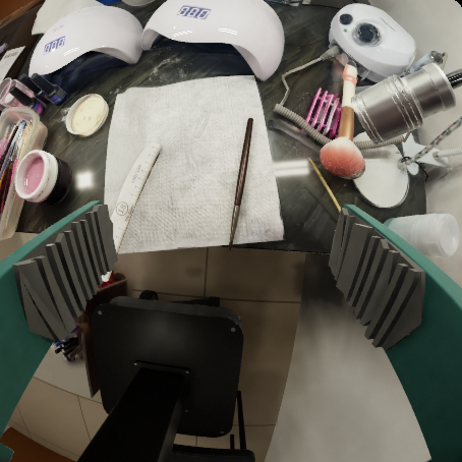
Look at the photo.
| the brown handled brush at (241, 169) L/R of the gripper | right |
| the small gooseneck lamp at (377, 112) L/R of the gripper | right |
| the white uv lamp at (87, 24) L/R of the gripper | left |
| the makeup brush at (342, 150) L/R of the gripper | right |
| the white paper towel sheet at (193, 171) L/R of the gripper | left |
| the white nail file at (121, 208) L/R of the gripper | left |
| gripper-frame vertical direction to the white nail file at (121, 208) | down |
